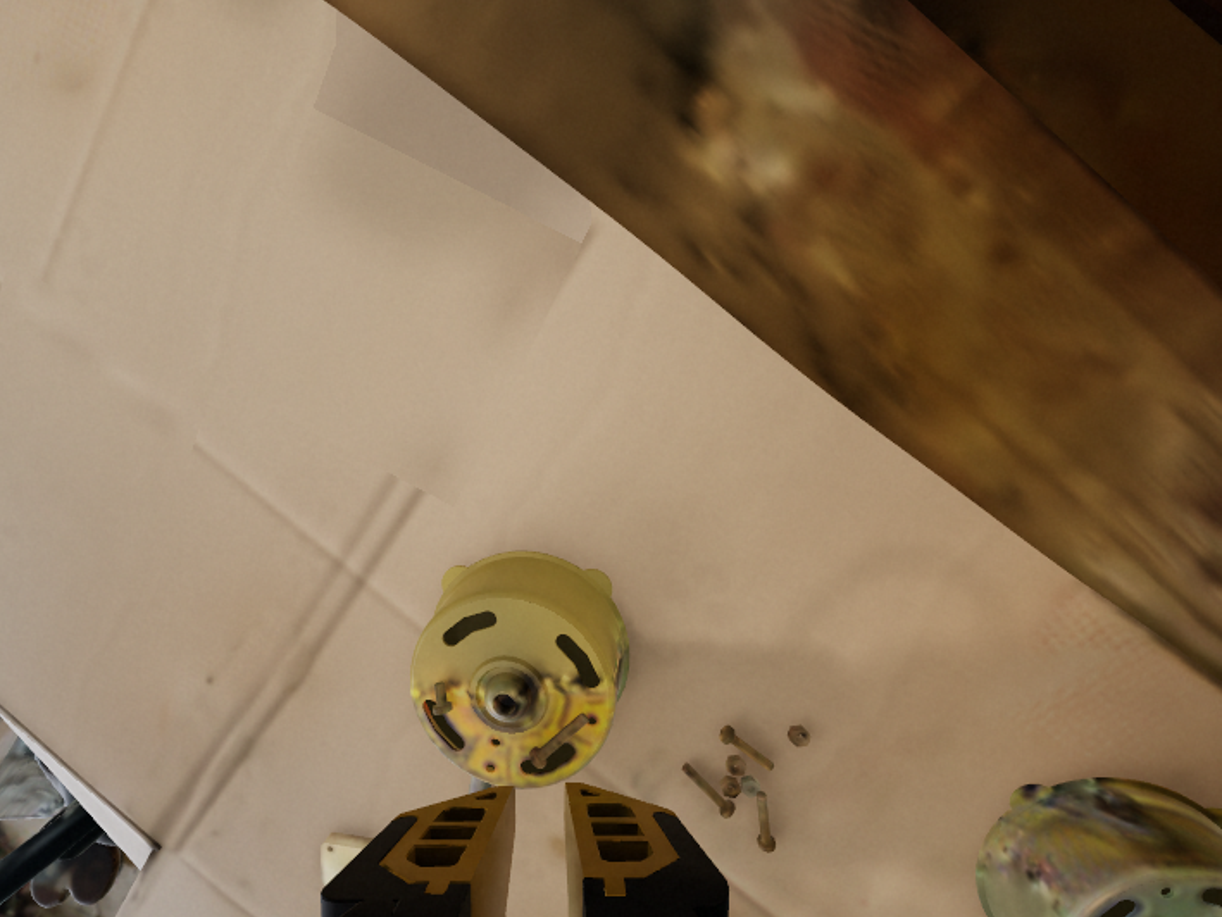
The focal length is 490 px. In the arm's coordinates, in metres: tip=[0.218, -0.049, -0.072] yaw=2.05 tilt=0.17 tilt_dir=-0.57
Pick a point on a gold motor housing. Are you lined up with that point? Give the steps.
Gold motor housing: at (509, 642)
Spot straight below the gripper: (555, 745)
Gap right in the image ≈ -0.016 m
Gap up in the image ≈ 0.037 m
Image right, in the arm's axes = (cos(yaw), sin(yaw)) = (cos(2.05), sin(2.05)) = (-0.461, 0.887)
Image up, in the arm's axes = (-sin(yaw), cos(yaw)) = (-0.887, -0.461)
Move = gap right * image right + gap up * image up = -0.016 * (-0.461, 0.887) + 0.037 * (-0.887, -0.461) = (-0.025, -0.031) m
Goal = tip + move = (0.218, -0.049) + (-0.025, -0.031) = (0.193, -0.080) m
Length of the move = sqrt((-0.025)^2 + (-0.031)^2) = 0.040 m
Lined up (within 0.02 m)? 0.040 >= 0.02, so no
